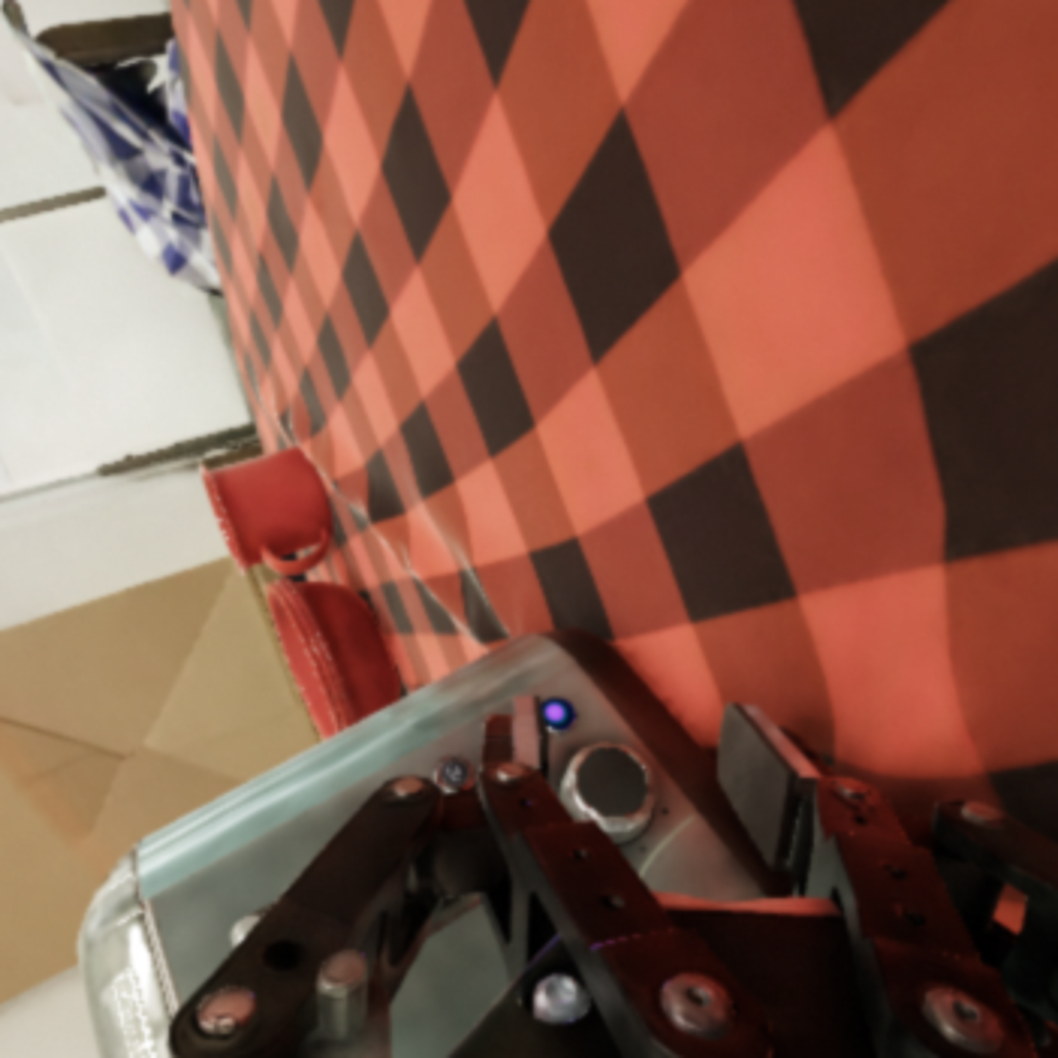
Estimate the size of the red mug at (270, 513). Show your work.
True size ≈ 9.7 cm
Edges: (257, 458), (286, 575)
Size in the image = sqrt((286 - 257)^2 + (575 - 458)^2) = 121 px
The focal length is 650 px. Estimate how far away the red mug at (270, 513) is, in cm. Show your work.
Distance from the camera = focal length * true size / size in the image = 650 * 9.7 / 121 = 52.1 cm
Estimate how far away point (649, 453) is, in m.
0.183
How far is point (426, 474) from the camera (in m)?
0.323
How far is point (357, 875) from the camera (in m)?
0.092
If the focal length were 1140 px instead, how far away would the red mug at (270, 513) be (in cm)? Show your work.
Distance from the camera = focal length * true size / size in the image = 1140 * 9.7 / 121 = 91.4 cm
